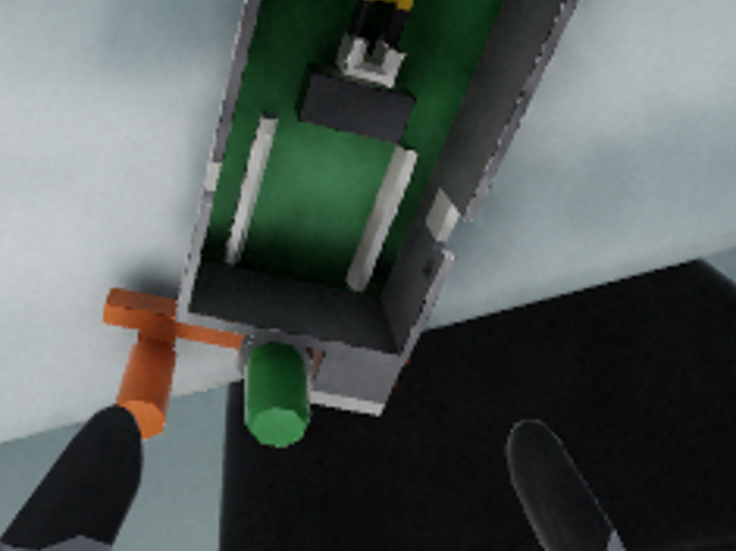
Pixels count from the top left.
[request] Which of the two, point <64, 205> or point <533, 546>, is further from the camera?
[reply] point <533, 546>
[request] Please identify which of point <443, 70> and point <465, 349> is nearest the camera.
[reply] point <443, 70>
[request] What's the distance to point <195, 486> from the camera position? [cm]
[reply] around 148.0 centimeters
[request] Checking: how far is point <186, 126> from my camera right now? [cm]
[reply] around 15.7 centimeters
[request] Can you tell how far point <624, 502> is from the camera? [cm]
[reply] around 33.8 centimeters
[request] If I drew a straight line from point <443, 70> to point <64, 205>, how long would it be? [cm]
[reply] around 11.8 centimeters
